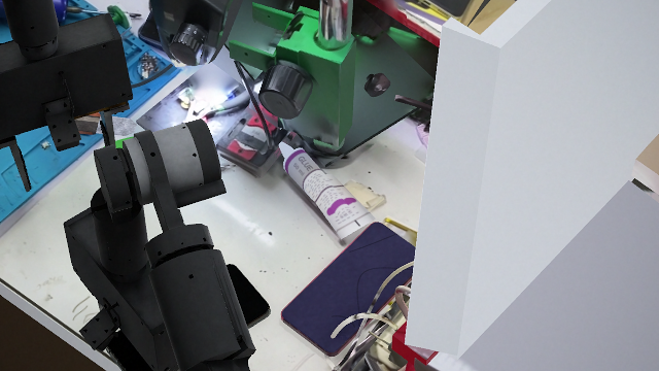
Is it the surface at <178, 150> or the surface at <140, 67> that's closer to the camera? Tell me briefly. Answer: The nearer one is the surface at <178, 150>.
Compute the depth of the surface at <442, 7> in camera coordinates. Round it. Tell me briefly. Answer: It's roughly 1.8 m from the lens.
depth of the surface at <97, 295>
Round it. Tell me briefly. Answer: Roughly 1.6 m.
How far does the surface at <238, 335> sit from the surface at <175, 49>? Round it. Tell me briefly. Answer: It comes to 0.4 m.
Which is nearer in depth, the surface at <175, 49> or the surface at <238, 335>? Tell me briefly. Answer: That's the surface at <238, 335>.
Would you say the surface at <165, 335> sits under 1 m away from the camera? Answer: no
